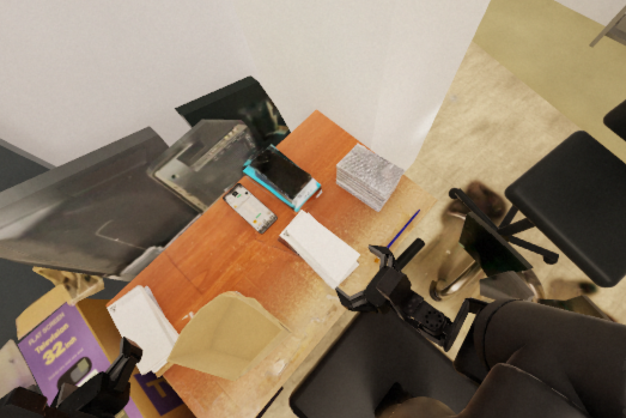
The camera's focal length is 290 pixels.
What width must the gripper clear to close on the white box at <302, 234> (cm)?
8.4cm
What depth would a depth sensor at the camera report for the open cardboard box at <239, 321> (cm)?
71.2cm
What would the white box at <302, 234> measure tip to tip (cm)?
18.3cm
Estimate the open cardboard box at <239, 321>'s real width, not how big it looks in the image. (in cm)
16.2cm
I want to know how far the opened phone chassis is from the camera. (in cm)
80.4cm
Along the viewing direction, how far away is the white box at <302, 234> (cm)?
71.0cm
